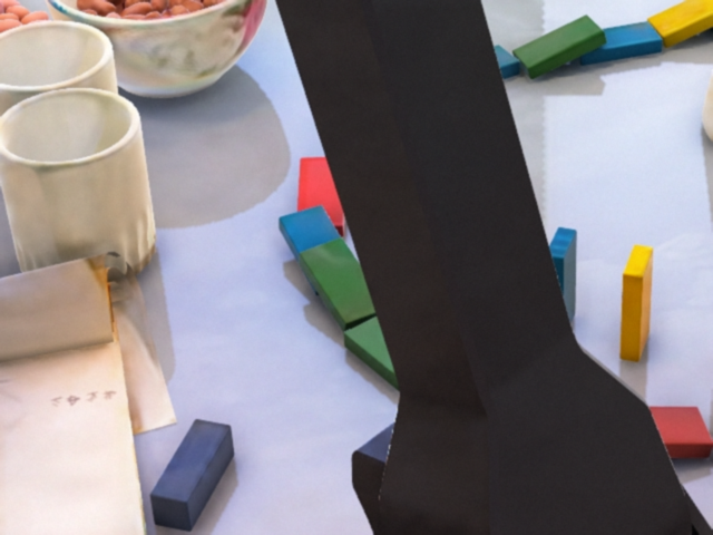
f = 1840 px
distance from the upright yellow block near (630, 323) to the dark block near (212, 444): 176mm
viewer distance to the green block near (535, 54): 939mm
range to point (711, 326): 769mm
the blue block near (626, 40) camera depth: 949mm
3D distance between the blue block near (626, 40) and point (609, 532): 491mm
